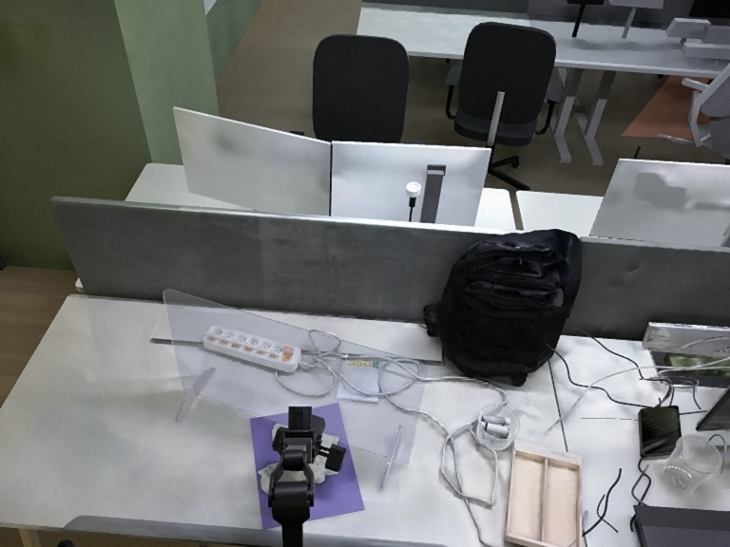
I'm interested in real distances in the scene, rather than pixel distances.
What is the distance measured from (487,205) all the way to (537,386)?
91.9 centimetres

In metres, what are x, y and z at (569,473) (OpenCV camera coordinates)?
(0.556, 0.544, 1.619)

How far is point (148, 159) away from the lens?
2.608 m

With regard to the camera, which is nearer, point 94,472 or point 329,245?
point 94,472

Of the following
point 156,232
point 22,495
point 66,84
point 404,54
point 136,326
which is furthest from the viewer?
point 404,54

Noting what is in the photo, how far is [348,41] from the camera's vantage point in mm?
2743

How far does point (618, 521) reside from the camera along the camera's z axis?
1.532 meters

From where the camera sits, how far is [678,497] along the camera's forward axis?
5.214 feet

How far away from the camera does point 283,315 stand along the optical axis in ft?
6.539

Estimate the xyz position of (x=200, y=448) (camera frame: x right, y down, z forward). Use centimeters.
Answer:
(-45.0, 47.9, 162.7)

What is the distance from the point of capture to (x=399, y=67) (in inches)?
110.08

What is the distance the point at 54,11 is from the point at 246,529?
76.67 inches

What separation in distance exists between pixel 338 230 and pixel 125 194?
1448 mm

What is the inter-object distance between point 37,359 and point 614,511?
1.708 metres

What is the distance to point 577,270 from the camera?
167.6 cm

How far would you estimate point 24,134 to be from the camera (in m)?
2.566

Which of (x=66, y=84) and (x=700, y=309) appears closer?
(x=700, y=309)
